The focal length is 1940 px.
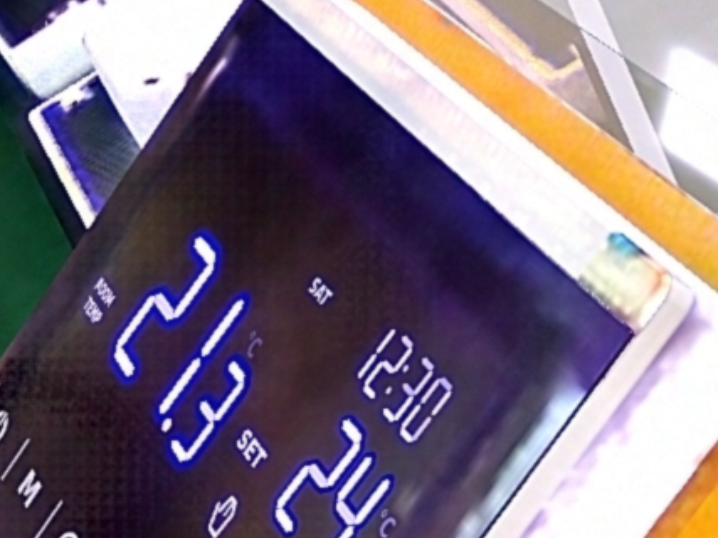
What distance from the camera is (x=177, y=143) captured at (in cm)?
23.0

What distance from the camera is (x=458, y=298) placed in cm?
18.1

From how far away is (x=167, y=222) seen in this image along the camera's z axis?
22.4cm

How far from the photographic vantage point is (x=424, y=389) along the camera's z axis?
179 mm

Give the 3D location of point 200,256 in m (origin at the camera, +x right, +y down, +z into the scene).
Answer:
(-0.018, -0.001, 0.216)

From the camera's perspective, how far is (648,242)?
7.05 inches

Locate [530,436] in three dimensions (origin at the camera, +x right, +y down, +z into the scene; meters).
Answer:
(0.015, 0.014, 0.167)

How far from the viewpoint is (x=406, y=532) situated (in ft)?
0.568

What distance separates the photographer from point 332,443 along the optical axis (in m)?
0.186

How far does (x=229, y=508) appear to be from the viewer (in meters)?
0.193

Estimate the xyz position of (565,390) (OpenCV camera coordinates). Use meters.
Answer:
(0.017, 0.010, 0.166)

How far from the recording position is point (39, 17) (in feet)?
1.560

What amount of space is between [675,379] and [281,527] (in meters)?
0.042
